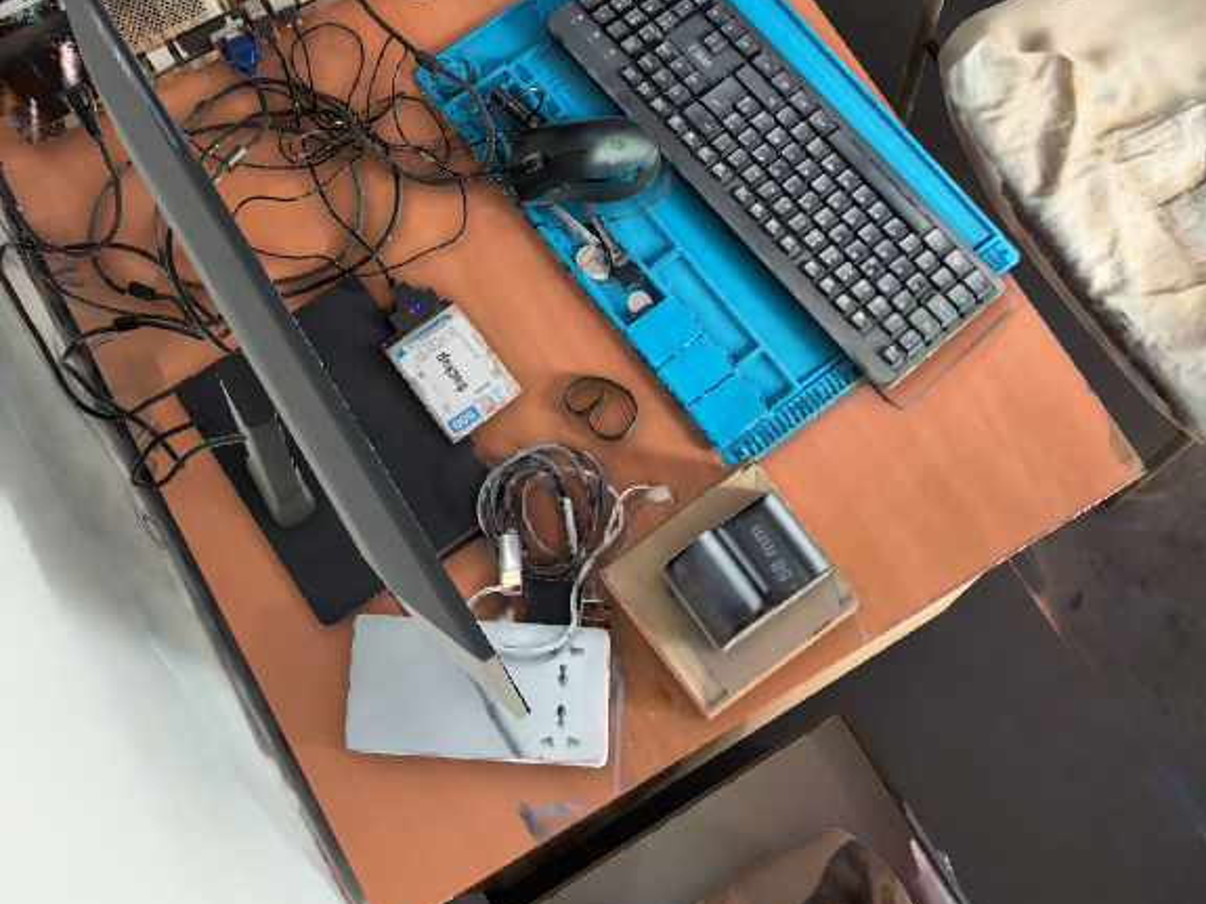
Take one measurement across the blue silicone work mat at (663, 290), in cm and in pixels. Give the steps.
Physical size ≈ 13.0 cm
Endpoints: (616, 329), (735, 233)
Apparent size = √((735 − 616)² + (329 − 233)²) = 153 px
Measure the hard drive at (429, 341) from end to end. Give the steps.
Physical size ≈ 13.0 cm
Endpoints: (394, 295), (487, 417)
Apparent size = √((487 − 394)² + (417 − 295)²) = 153 px
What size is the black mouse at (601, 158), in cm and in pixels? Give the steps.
Physical size ≈ 12.7 cm
Endpoints: (507, 162), (660, 157)
Apparent size = √((660 − 507)² + (162 − 157)²) = 153 px
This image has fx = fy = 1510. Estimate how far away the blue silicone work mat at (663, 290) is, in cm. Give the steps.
Distance from the camera = focal length × physical size ÷ apparent size = 1510 × 13.0 ÷ 153 = 128.3 cm
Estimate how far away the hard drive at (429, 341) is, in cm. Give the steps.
Distance from the camera = focal length × physical size ÷ apparent size = 1510 × 13.0 ÷ 153 = 128.3 cm
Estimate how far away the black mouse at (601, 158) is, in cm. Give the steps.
Distance from the camera = focal length × physical size ÷ apparent size = 1510 × 12.7 ÷ 153 = 125.3 cm
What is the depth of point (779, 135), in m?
1.27
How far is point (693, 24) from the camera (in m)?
1.31
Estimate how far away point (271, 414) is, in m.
1.01
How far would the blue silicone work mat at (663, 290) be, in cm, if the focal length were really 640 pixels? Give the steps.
Distance from the camera = focal length × physical size ÷ apparent size = 640 × 13.0 ÷ 153 = 54.4 cm
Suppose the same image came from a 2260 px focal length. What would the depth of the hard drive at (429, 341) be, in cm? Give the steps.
Distance from the camera = focal length × physical size ÷ apparent size = 2260 × 13.0 ÷ 153 = 192.0 cm
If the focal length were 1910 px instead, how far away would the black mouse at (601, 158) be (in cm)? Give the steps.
Distance from the camera = focal length × physical size ÷ apparent size = 1910 × 12.7 ÷ 153 = 158.5 cm
